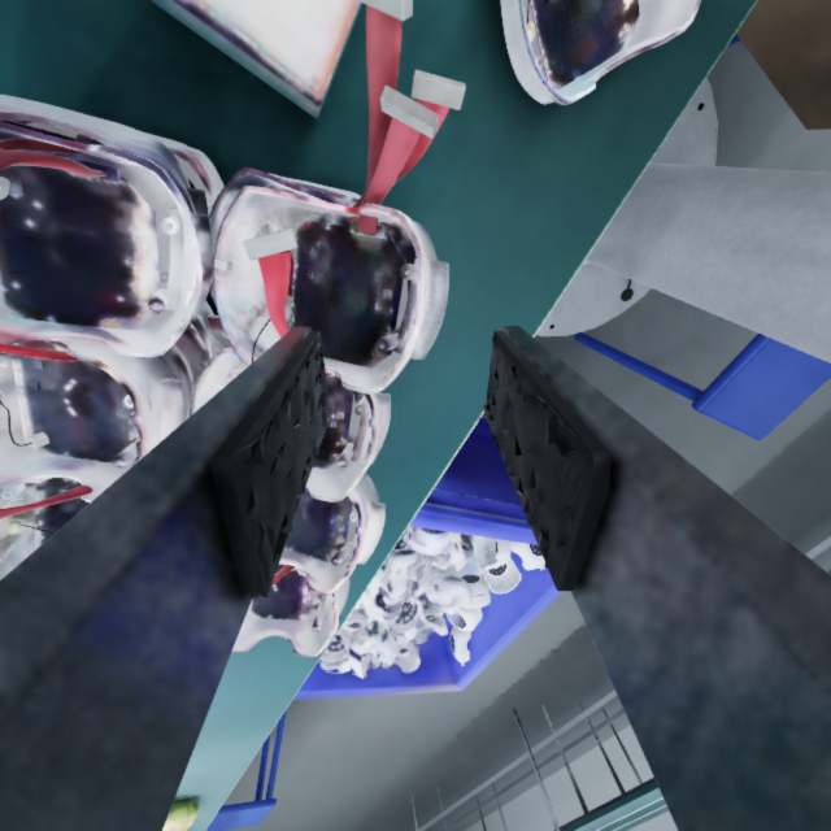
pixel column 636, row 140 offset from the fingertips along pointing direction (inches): 7.5
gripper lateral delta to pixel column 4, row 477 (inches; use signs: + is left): 6.6
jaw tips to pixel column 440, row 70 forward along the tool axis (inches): 6.5
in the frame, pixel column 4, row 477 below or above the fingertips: below
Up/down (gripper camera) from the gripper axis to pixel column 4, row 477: down
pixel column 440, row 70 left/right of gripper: right
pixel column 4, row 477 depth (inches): 6.4
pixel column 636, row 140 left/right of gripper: right
